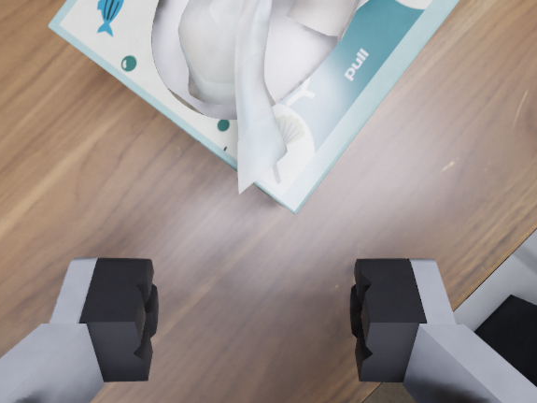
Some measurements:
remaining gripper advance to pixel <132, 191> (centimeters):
18
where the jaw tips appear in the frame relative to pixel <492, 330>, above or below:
above
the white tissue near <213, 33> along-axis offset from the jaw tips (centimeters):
8
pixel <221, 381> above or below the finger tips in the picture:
below
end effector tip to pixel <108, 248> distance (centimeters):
24
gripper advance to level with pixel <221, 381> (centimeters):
11
